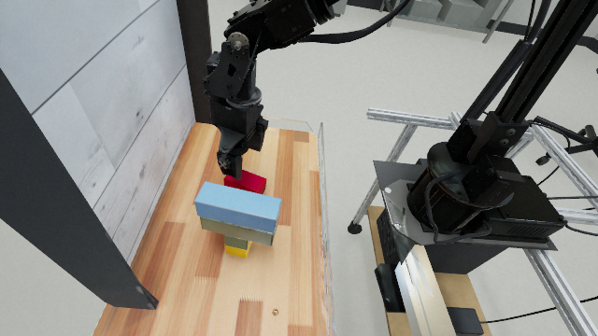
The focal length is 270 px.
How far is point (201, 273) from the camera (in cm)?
34.9
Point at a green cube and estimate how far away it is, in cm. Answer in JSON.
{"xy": [244, 245], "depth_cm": 33.9}
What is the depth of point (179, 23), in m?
0.401
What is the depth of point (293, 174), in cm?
48.4
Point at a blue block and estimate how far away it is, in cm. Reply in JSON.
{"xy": [241, 213], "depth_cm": 28.7}
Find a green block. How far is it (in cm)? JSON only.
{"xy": [222, 229], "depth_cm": 31.8}
